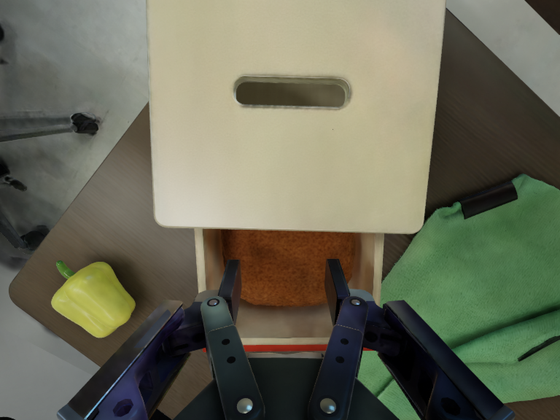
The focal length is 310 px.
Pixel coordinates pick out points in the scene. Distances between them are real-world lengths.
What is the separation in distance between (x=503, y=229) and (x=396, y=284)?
0.347 feet

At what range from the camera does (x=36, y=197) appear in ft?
3.273

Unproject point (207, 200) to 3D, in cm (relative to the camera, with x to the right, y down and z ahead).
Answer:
(-3.9, -0.5, 16.7)

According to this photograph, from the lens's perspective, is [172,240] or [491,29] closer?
[172,240]

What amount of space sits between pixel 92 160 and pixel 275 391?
42.58 inches

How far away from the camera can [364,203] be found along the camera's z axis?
16.7cm

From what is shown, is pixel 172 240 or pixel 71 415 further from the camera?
pixel 172 240

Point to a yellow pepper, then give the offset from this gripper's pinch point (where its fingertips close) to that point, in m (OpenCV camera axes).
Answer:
[104,310], offset (-0.145, 0.044, 0.058)

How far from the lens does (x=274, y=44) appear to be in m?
0.155

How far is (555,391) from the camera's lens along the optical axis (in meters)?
0.288

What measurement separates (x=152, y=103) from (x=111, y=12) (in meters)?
1.039

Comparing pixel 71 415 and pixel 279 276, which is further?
pixel 279 276

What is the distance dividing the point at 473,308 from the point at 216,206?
26.3 centimetres

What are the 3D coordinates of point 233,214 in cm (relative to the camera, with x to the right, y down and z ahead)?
(-2.5, 0.2, 16.8)

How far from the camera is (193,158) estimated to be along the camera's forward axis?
0.535ft

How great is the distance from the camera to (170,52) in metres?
0.155

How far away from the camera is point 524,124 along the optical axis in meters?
0.267

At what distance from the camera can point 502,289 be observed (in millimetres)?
285
